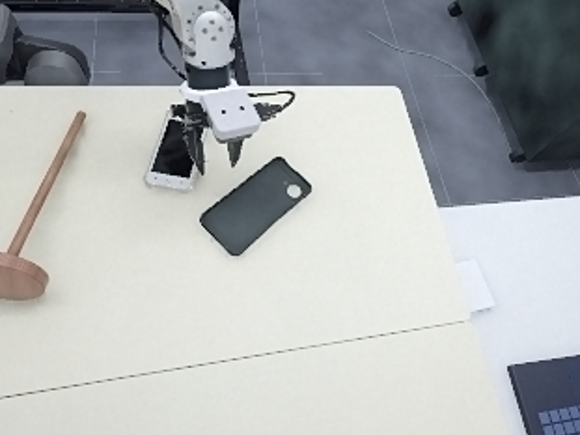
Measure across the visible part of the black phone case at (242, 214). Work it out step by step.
Real size ~ 15.3 cm
Edge pixels: (214, 240), (294, 169)
Size in pixels = sqrt((294 - 214)**2 + (240 - 169)**2) = 107 px
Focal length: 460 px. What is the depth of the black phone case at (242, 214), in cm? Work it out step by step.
Distance = focal length * real size / size in pixels = 460 * 15.3 / 107 = 65.8 cm
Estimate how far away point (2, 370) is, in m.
0.48
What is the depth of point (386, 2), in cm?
215.1
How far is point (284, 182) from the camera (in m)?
0.66
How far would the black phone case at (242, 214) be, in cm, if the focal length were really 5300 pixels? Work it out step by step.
Distance = focal length * real size / size in pixels = 5300 * 15.3 / 107 = 757.9 cm
